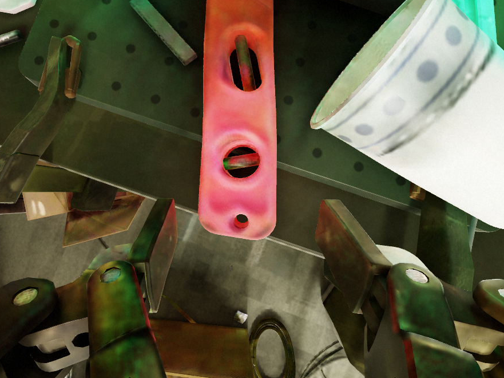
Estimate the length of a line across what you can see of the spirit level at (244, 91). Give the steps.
Physical span ≈ 3.8 cm
Endpoints: (203, 90), (275, 93)
Apparent span = √((275 - 203)² + (93 - 90)²) = 72 px
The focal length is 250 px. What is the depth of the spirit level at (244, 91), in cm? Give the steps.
Depth = focal length × physical span / apparent span = 250 × 3.8 / 72 = 13.2 cm
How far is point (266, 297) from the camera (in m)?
0.890
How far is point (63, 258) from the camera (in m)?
0.905
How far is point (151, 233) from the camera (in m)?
0.084
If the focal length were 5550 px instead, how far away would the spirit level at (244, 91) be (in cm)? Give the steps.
Depth = focal length × physical span / apparent span = 5550 × 3.8 / 72 = 292.9 cm
